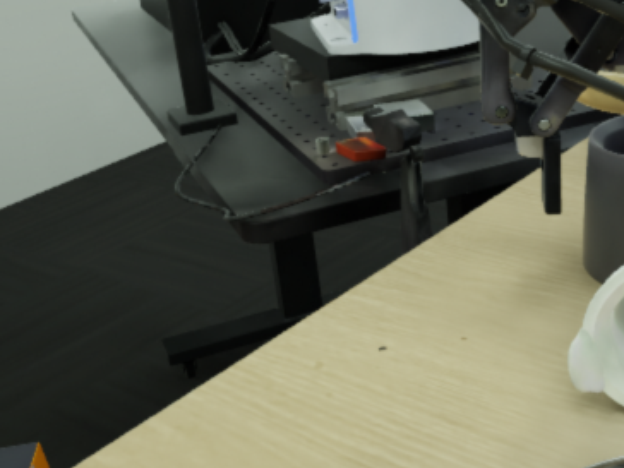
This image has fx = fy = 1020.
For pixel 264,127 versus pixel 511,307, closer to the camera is pixel 511,307.
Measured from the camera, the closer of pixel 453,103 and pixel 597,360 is pixel 597,360.
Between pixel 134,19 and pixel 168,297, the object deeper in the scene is pixel 168,297.
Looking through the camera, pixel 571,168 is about 74.3 cm away.
